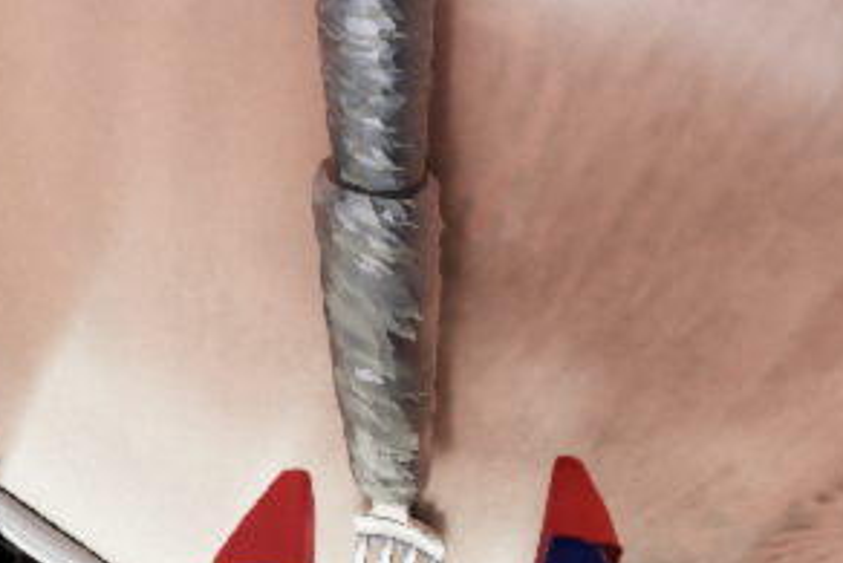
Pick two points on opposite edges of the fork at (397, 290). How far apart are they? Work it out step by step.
Actual size ≈ 1.8 cm
Edges: (323, 293), (441, 289)
Size in pixels = sqrt((441 - 323)^2 + (293 - 289)^2) = 118 px
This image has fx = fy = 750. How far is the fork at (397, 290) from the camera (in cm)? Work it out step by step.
Distance = focal length * actual size / size in pixels = 750 * 1.8 / 118 = 11.4 cm
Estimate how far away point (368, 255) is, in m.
0.102
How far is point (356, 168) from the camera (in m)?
0.096
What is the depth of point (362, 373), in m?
0.123
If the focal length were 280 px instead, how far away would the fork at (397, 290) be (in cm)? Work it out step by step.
Distance = focal length * actual size / size in pixels = 280 * 1.8 / 118 = 4.3 cm
